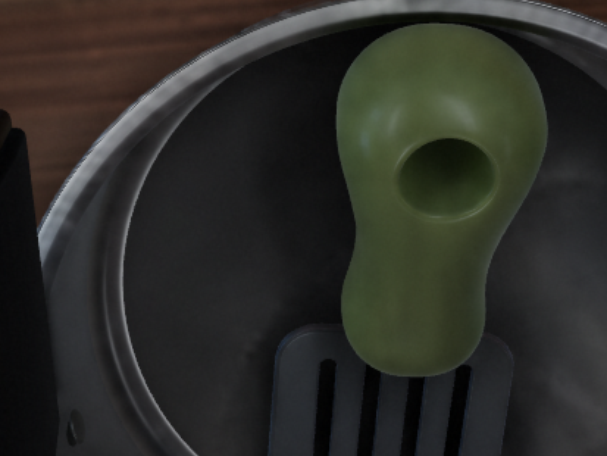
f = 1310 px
Question: quick q: the green spatula located at column 449, row 103 under 9cm from the cam?
Answer: no

Question: camera to the surface at column 262, row 184 distance pls
Measure in cm. Reply in plain English.
Answer: The surface at column 262, row 184 is at a depth of 17.8cm.

Question: Is the surface at column 595, row 455 nearer than 10cm to the camera or not?
Answer: no

Question: how far away is the surface at column 525, row 183 from the camera in this shot
Measure in cm. Reply in plain English.
Answer: The surface at column 525, row 183 is at a depth of 13.7cm.

